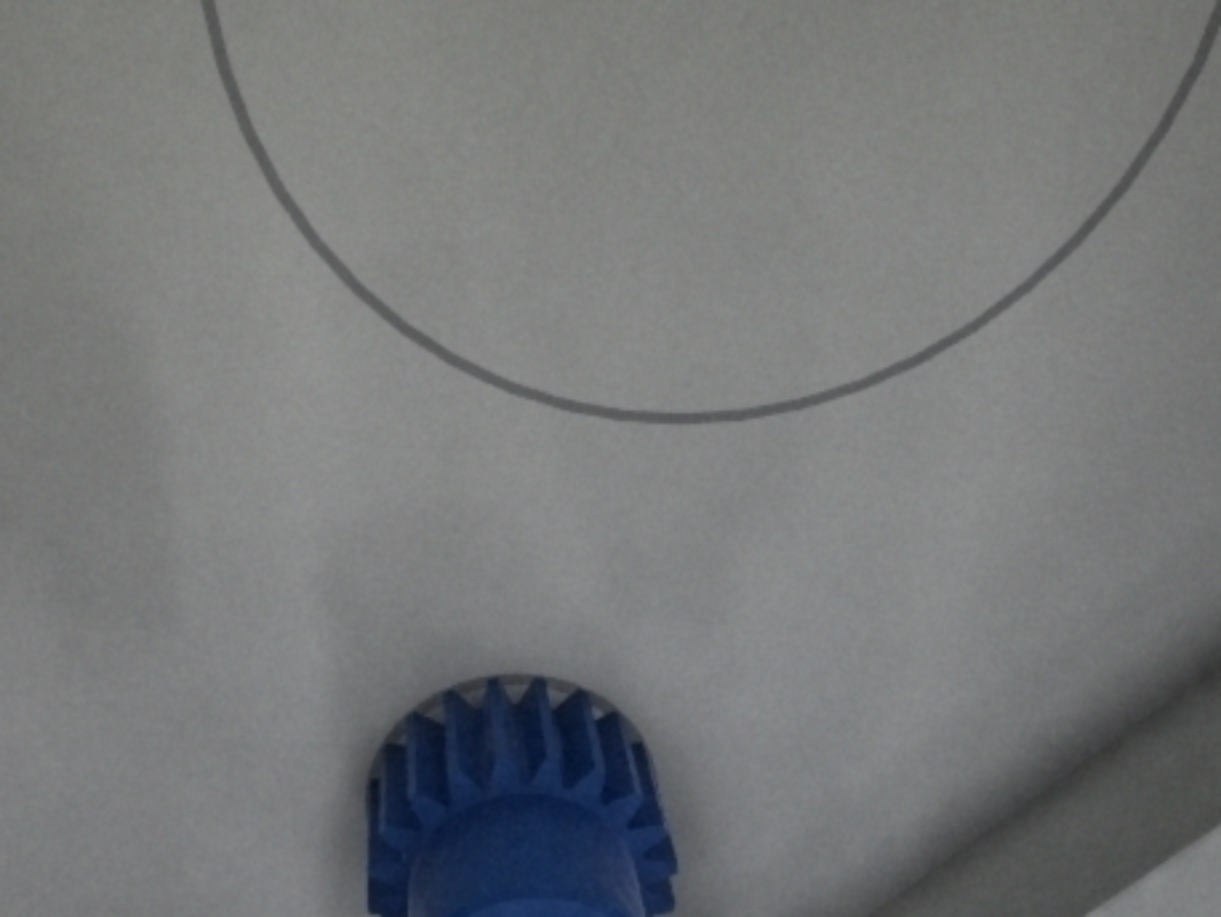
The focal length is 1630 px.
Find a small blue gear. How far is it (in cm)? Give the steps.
Location: (459, 873)
Edges: (367, 878), (669, 878)
Apparent size = 669 - 367 = 302 px
Real size ≈ 2.1 cm
Distance = focal length * real size / apparent size = 1630 * 2.1 / 302 = 11.3 cm
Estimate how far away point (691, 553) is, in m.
0.114
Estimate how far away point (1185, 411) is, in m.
0.110
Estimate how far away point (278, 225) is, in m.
0.103
